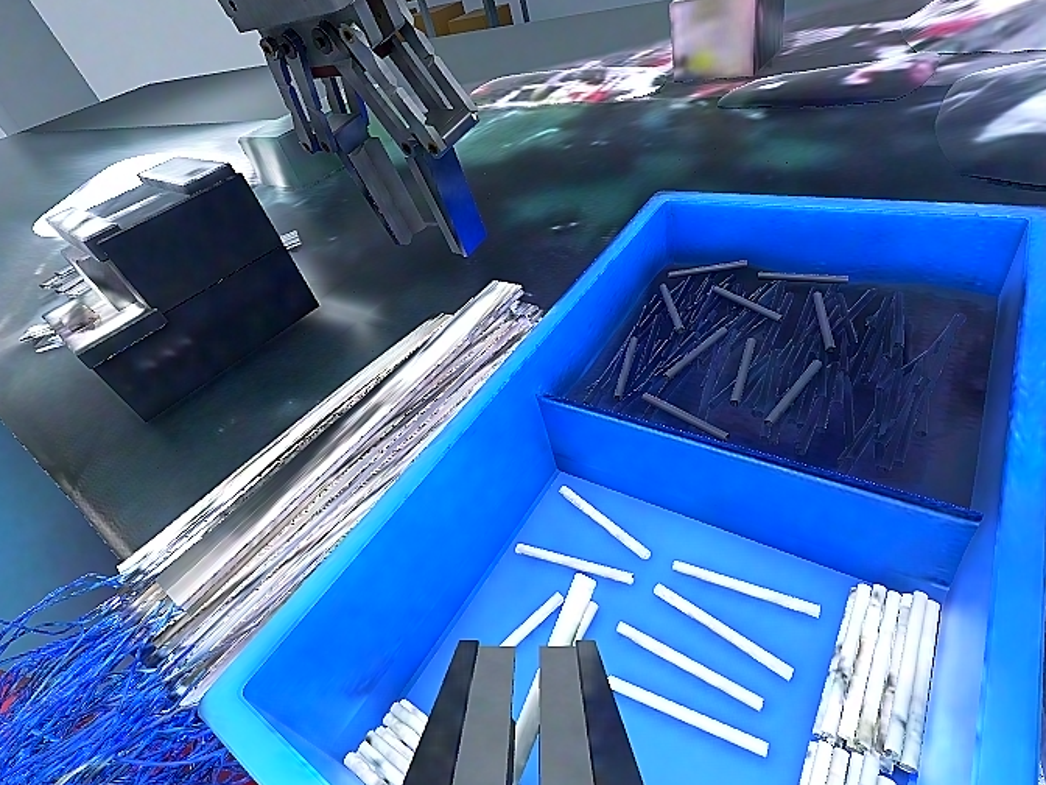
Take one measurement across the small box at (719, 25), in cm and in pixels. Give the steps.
Physical span ≈ 17.0 cm
Edge pixels: (671, 29), (782, 21)
Span in pixels = √((782 − 671)² + (29 − 21)²) = 111 px
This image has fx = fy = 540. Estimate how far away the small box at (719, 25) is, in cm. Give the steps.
Depth = focal length × physical span ÷ span in pixels = 540 × 17.0 ÷ 111 = 82.7 cm
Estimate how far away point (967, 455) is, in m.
0.22
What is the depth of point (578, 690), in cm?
9.7
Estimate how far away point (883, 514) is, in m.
0.20
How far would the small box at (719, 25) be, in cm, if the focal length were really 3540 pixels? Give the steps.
Depth = focal length × physical span ÷ span in pixels = 3540 × 17.0 ÷ 111 = 542.2 cm
